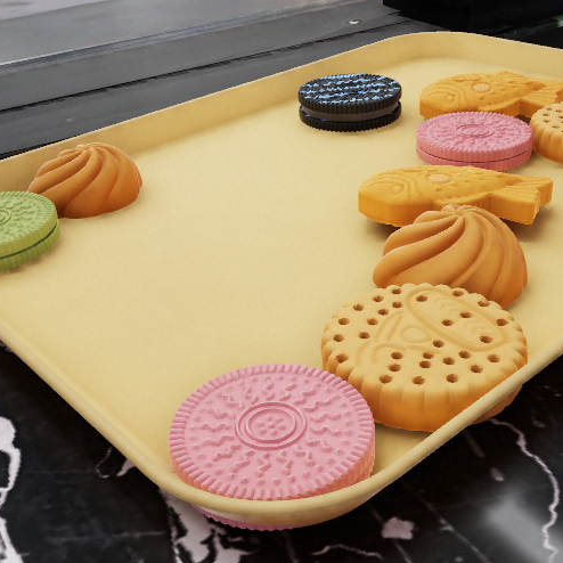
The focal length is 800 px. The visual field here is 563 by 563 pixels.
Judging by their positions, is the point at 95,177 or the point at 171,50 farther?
the point at 171,50

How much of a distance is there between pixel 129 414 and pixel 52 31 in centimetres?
43.2

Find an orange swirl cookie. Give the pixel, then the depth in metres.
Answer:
(87,185), 0.289 metres

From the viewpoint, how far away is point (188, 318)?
9.00 inches

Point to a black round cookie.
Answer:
[375,111]

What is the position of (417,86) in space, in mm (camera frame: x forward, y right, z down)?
(399, 68, -97)

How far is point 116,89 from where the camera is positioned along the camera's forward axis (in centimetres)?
42.5

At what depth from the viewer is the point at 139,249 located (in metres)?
0.267

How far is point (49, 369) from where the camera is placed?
18.9cm

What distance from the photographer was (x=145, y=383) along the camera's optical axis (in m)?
0.204

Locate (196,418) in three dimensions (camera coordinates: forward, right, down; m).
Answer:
(0.176, -0.019, 0.030)

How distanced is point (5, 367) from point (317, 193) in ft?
0.428

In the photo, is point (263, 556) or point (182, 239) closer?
point (263, 556)

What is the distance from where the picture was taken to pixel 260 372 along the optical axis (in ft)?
0.622

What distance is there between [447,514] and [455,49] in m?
0.322

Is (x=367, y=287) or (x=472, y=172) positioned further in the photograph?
(x=472, y=172)

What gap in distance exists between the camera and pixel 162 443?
18.4 centimetres

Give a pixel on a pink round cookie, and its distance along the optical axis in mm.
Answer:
(480, 147), 301 mm

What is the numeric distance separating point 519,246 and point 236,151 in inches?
5.70

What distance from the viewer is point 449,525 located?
162 millimetres
